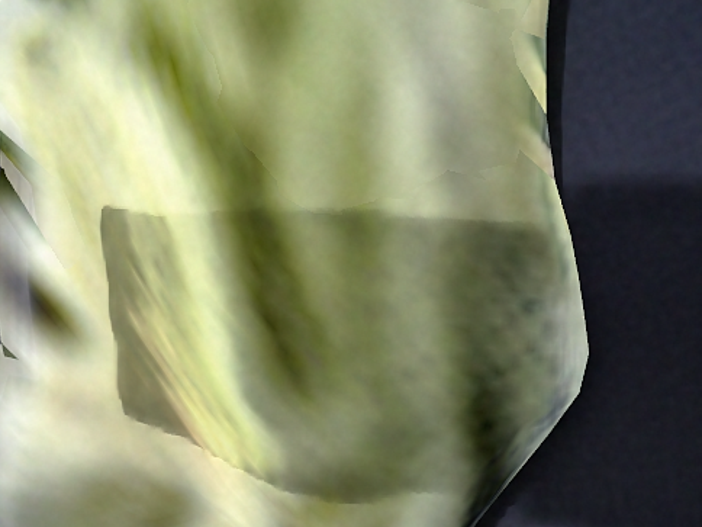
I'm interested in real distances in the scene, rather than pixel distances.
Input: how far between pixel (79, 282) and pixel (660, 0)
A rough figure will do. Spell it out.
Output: Seven centimetres
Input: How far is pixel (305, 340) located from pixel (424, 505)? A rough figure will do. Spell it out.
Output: Two centimetres
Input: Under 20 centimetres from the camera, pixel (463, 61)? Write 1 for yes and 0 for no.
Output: 1
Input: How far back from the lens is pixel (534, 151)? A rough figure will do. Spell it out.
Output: Ten centimetres
